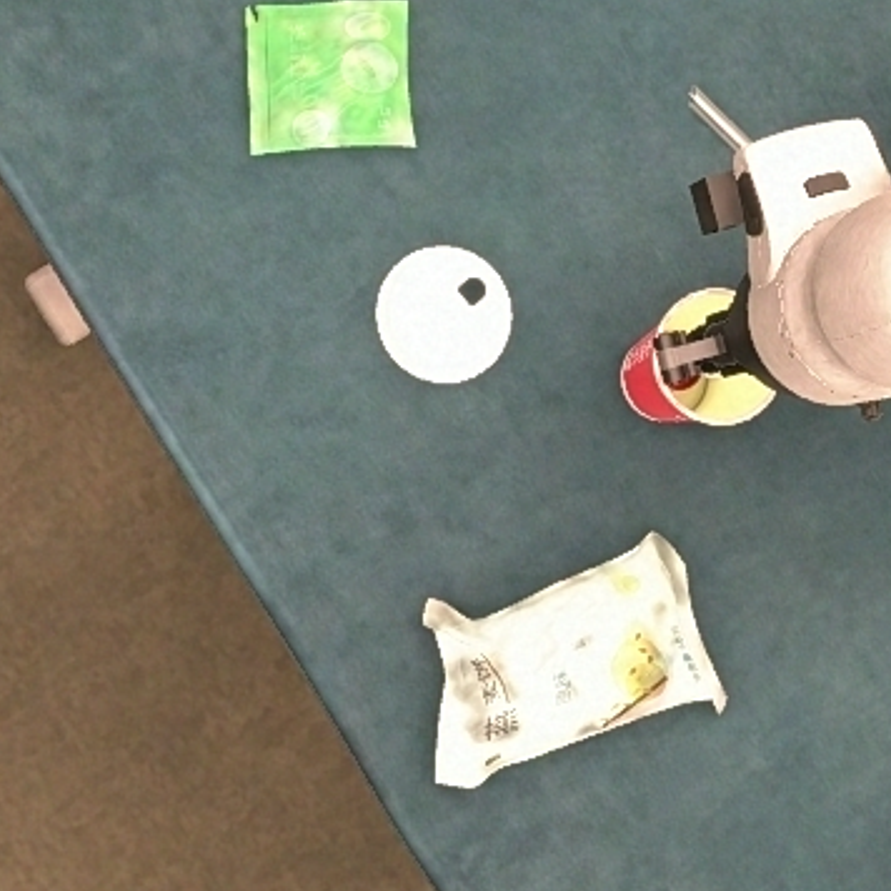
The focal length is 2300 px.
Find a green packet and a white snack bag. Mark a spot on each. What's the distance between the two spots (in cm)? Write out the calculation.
Green packet: pixel (359, 61), depth ≈ 133.9 cm
White snack bag: pixel (639, 654), depth ≈ 132.0 cm
Difference in the image plane ≈ 38.0 cm
Depth difference = 133.9 - 132.0 = 1.9 cm
Straight-line distance = sqrt(difference in the image plane^2 + depth difference^2) = sqrt(38.0^2 + 1.9^2) = 38.0 cm
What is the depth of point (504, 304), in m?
1.337
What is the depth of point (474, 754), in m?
1.301
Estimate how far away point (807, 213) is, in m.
1.054
